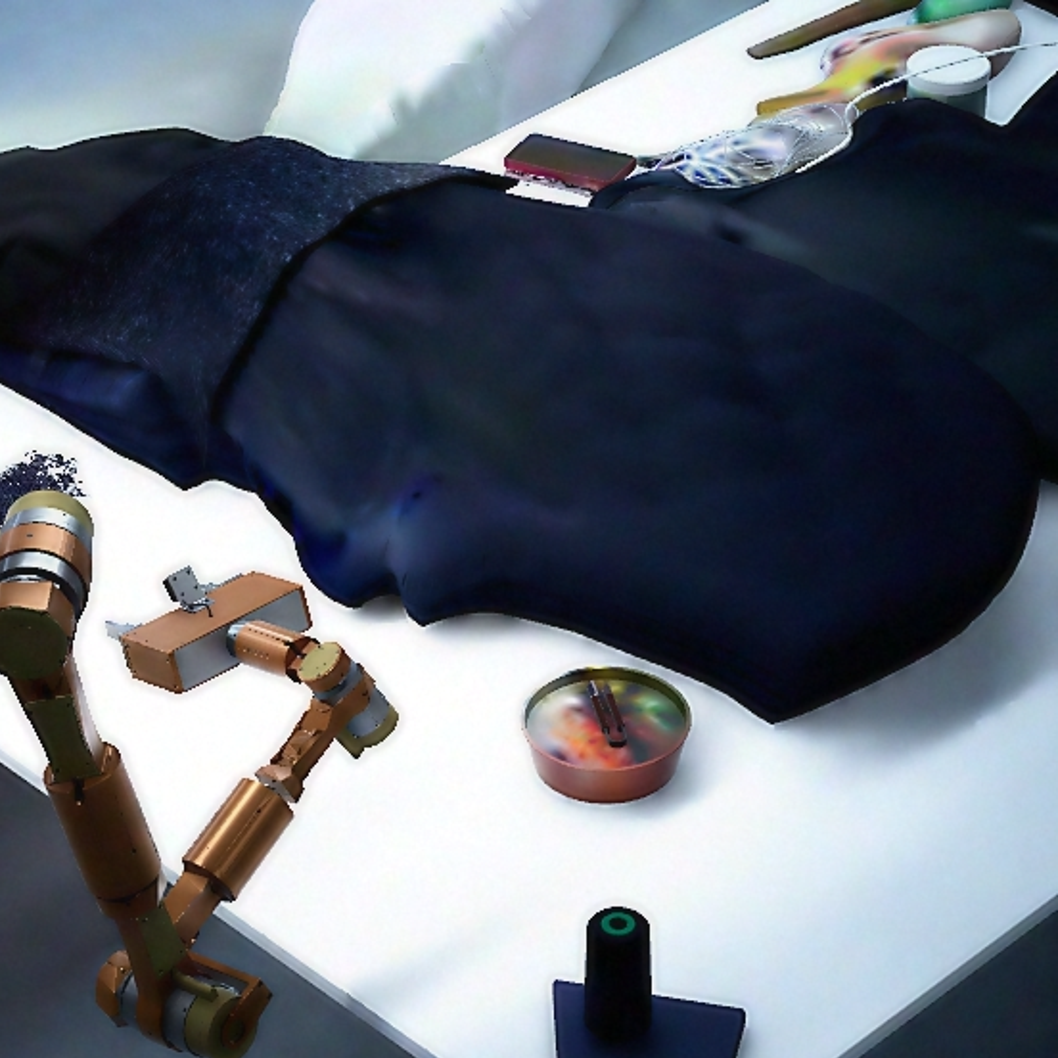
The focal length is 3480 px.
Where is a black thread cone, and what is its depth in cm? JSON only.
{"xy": [612, 943], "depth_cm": 296.1}
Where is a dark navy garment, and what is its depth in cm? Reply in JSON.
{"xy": [184, 305], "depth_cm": 372.0}
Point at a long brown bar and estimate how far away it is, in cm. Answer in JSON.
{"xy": [802, 37], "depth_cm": 458.9}
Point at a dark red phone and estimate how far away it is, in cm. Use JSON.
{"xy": [558, 154], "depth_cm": 432.3}
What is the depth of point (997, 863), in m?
3.227
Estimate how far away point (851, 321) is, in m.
3.699
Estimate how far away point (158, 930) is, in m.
2.883
